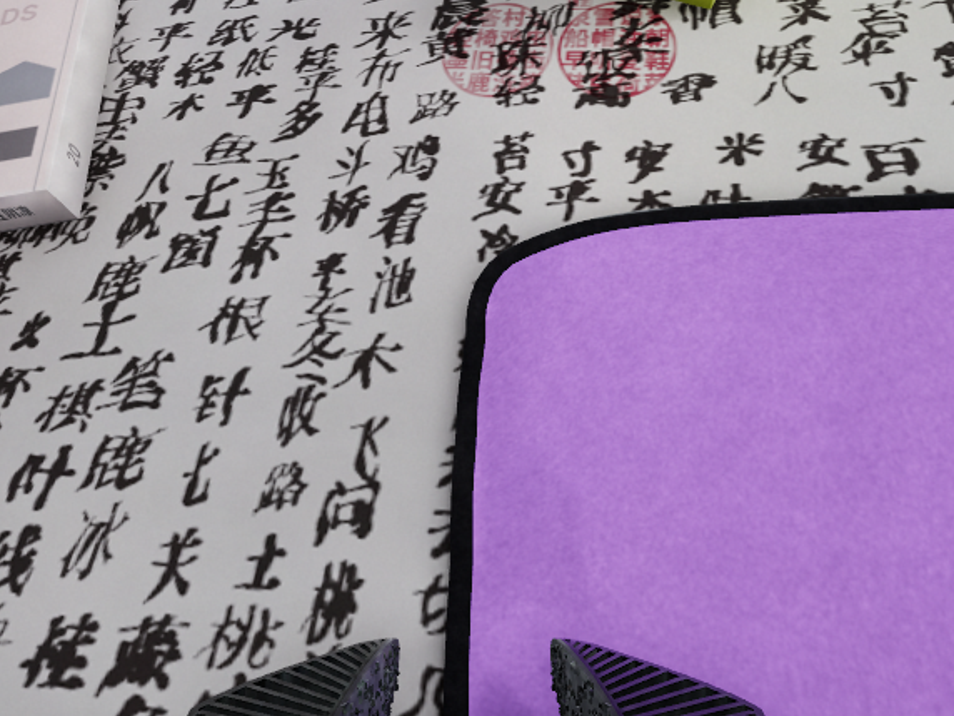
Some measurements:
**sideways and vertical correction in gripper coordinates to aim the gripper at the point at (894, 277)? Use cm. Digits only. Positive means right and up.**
13.5, 9.4

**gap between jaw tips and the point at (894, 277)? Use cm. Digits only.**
17.5

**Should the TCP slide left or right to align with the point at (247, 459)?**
left

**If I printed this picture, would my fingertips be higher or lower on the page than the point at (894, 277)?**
lower

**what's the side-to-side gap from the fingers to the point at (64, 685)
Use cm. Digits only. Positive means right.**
-12.0

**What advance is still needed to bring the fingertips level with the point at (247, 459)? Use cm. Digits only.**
6.4

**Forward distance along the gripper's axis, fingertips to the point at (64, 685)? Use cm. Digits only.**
4.1

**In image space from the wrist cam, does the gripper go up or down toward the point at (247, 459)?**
up

